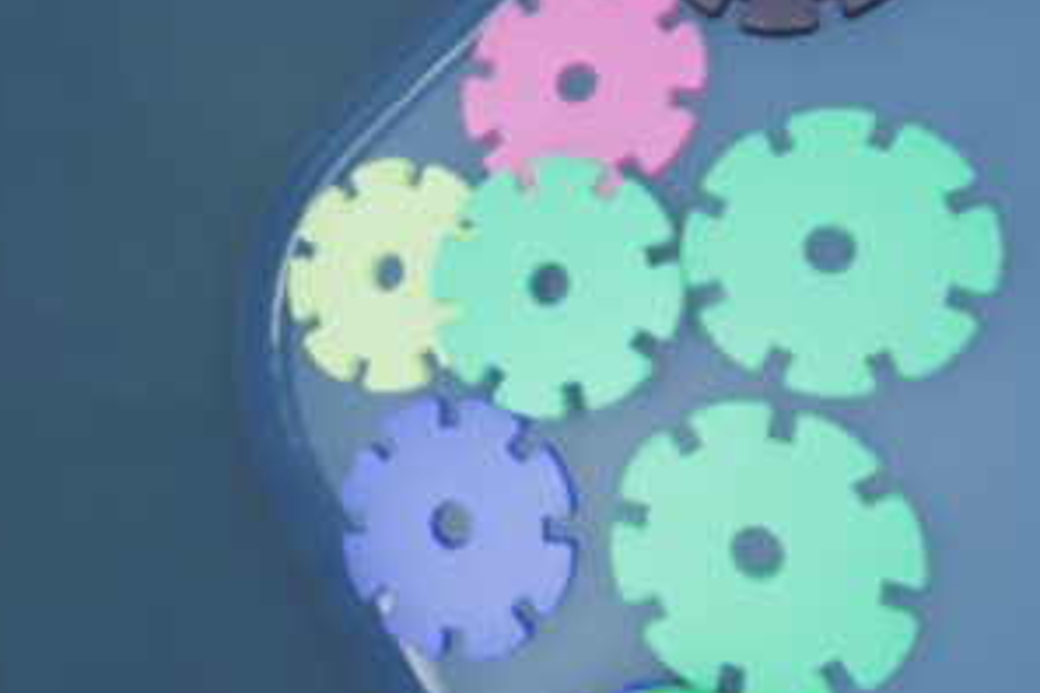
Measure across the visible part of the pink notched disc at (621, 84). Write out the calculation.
Real span: about 2.8 cm
Opposite edges: (493, 73), (703, 91)
Span in the image = sqrt((703 - 493)^2 + (91 - 73)^2) = 211 px
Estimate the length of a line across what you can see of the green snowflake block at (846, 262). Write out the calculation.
Real span: about 2.8 cm
Opposite edges: (788, 123), (884, 353)
Span in the image = sqrt((884 - 788)^2 + (353 - 123)^2) = 249 px
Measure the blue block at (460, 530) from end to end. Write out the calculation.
Real span: about 2.8 cm
Opposite edges: (460, 399), (460, 630)
Span in the image = 630 - 399 = 231 px
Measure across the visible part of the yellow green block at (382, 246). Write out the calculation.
Real span: about 2.9 cm
Opposite edges: (365, 359), (397, 157)
Span in the image = sqrt((397 - 365)^2 + (359 - 157)^2) = 205 px
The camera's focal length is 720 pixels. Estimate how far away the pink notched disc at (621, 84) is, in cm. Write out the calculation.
Distance = focal length * real span / span in the image = 720 * 2.8 / 211 = 9.6 cm
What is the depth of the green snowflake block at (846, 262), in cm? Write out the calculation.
Distance = focal length * real span / span in the image = 720 * 2.8 / 249 = 8.1 cm
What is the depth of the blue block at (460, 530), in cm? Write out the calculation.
Distance = focal length * real span / span in the image = 720 * 2.8 / 231 = 8.7 cm
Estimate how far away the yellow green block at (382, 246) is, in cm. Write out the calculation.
Distance = focal length * real span / span in the image = 720 * 2.9 / 205 = 10.2 cm
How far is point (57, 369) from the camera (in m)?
0.083
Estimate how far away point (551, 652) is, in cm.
8.8
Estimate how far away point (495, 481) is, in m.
0.091
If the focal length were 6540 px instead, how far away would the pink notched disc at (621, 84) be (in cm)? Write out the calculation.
Distance = focal length * real span / span in the image = 6540 * 2.8 / 211 = 86.8 cm
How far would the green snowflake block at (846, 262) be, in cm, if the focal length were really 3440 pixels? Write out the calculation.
Distance = focal length * real span / span in the image = 3440 * 2.8 / 249 = 38.7 cm
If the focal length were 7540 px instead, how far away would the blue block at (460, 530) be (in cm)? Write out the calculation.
Distance = focal length * real span / span in the image = 7540 * 2.8 / 231 = 91.4 cm
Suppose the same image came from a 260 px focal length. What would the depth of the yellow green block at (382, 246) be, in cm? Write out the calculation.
Distance = focal length * real span / span in the image = 260 * 2.9 / 205 = 3.7 cm
